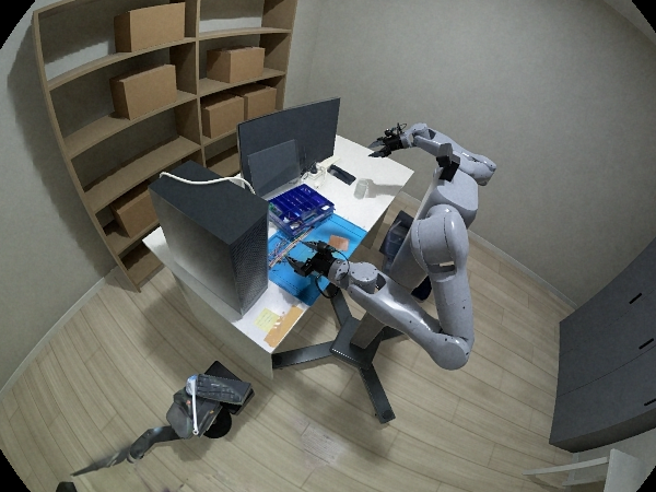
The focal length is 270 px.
<question>Relative to the camera, is the black computer tower at pixel (226,222) farther off than the grey translucent panel at pixel (280,177)? Reply YES or NO.</question>
<answer>NO.</answer>
<question>Which of the two, point (91,97) or point (192,219), is further from the camera?</question>
<answer>Point (91,97).</answer>
<question>Point (386,317) and point (383,331): which is further from the camera?</question>
<answer>Point (383,331).</answer>
